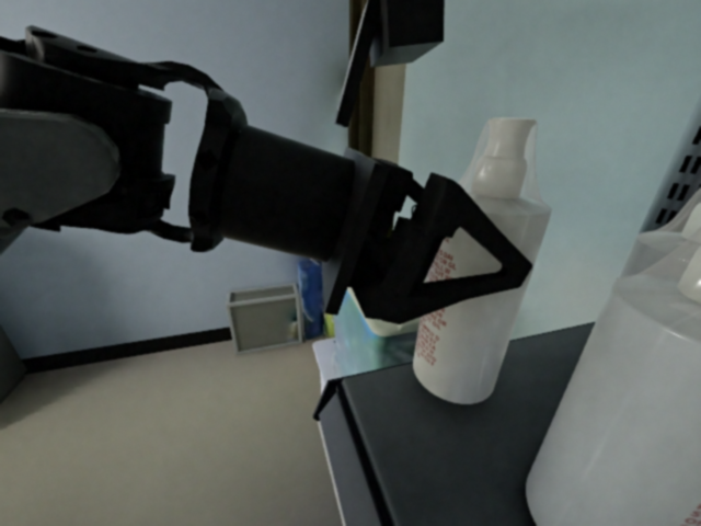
* **farther target (the grey crate located at (x=259, y=315), pixel (x=211, y=29)):** the grey crate located at (x=259, y=315)
* **pixel (x=92, y=185)–the grey crate located at (x=259, y=315) distance:** 183 cm
* **depth order pixel (x=92, y=185) vs pixel (x=231, y=449) - farther:** pixel (x=231, y=449)
* **pixel (x=599, y=293) depth:** 44 cm
* **pixel (x=265, y=219) camera depth:** 13 cm
* **more distant: pixel (x=93, y=144) or pixel (x=311, y=78):** pixel (x=311, y=78)
* **direct distance pixel (x=211, y=29)–pixel (x=265, y=219):** 172 cm
